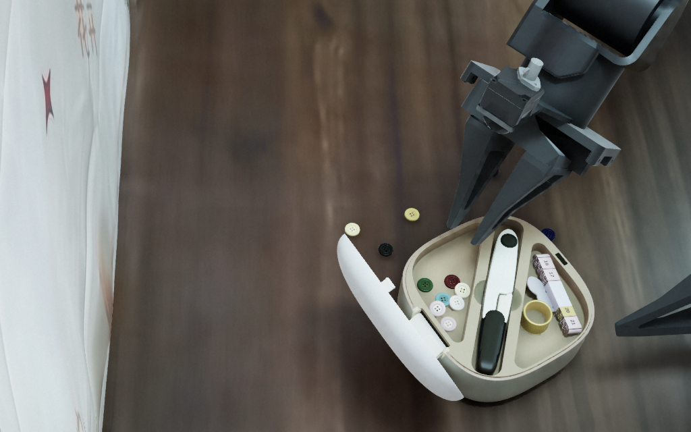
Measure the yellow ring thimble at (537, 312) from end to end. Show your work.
Actual size ≈ 2.3 cm
Endpoints: (529, 332), (543, 301)
Apparent size = √((543 - 529)² + (332 - 301)²) = 34 px
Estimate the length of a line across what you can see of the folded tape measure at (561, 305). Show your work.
Actual size ≈ 6.3 cm
Endpoints: (539, 254), (574, 333)
Apparent size = √((574 - 539)² + (333 - 254)²) = 86 px
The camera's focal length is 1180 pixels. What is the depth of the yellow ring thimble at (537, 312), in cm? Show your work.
Depth = focal length × actual size / apparent size = 1180 × 2.3 / 34 = 79.8 cm
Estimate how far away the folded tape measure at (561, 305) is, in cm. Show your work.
Depth = focal length × actual size / apparent size = 1180 × 6.3 / 86 = 86.4 cm
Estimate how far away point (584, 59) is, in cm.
71.3
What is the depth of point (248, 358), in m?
0.807
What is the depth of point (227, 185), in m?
0.886
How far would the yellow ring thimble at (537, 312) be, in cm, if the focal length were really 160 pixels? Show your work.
Depth = focal length × actual size / apparent size = 160 × 2.3 / 34 = 10.8 cm
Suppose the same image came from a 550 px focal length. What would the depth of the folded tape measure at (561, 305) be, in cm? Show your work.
Depth = focal length × actual size / apparent size = 550 × 6.3 / 86 = 40.3 cm
